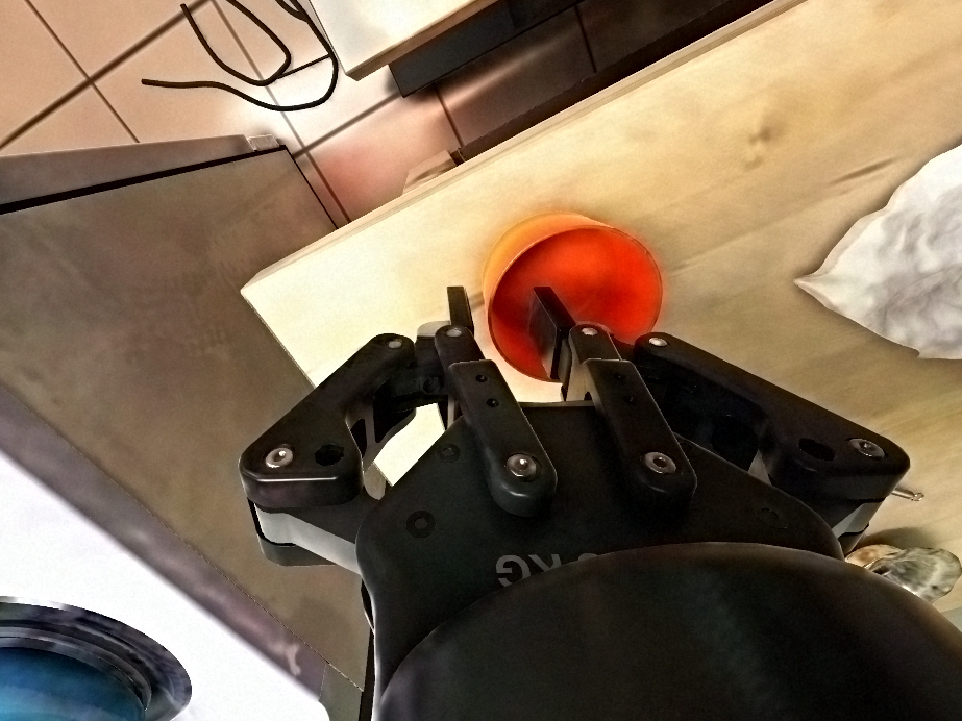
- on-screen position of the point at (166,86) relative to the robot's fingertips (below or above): above
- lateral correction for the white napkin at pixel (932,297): right
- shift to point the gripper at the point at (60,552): left 29.9 cm and down 21.5 cm
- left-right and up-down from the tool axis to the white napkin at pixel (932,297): right 24.7 cm and down 1.7 cm
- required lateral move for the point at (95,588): left
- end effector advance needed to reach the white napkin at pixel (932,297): 4.5 cm
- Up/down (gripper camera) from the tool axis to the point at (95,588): down
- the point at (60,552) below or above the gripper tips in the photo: below
